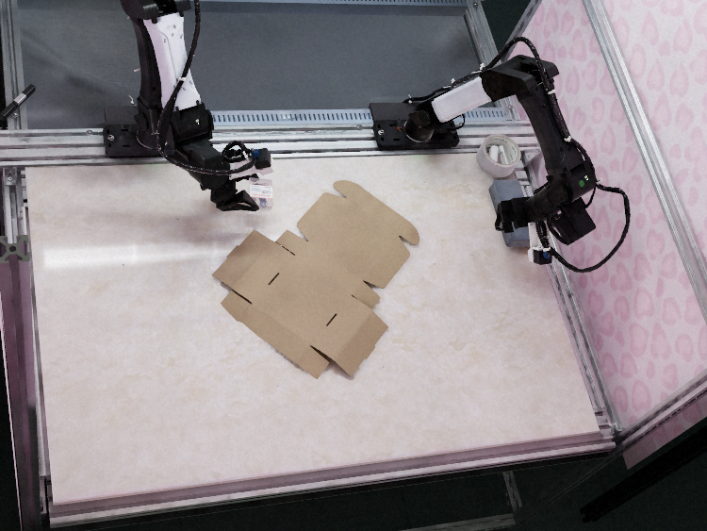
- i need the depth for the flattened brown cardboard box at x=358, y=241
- 2.24 meters
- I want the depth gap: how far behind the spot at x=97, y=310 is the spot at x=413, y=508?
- 0.78 meters
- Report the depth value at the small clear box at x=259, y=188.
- 2.18 meters
